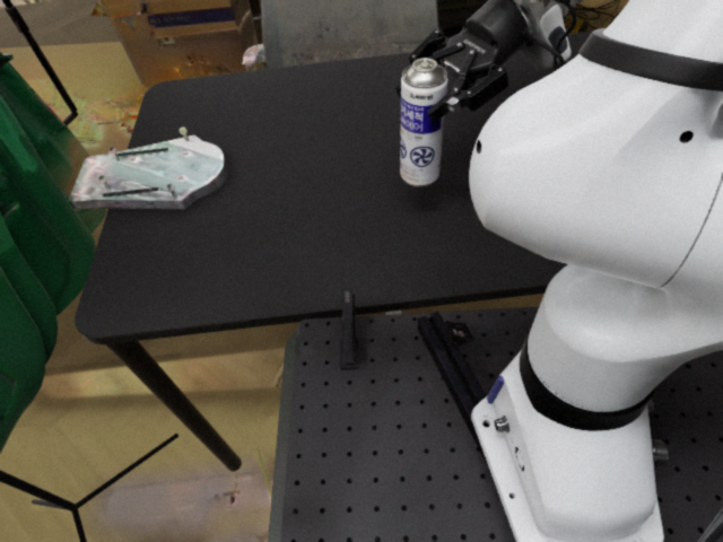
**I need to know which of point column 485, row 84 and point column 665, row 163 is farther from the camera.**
point column 485, row 84

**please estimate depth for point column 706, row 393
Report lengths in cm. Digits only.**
59.0

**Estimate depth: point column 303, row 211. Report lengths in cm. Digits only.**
85.5

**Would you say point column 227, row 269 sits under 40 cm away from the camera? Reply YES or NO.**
NO

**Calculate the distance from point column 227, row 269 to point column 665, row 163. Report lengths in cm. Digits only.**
65.6

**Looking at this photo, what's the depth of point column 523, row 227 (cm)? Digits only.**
29.6

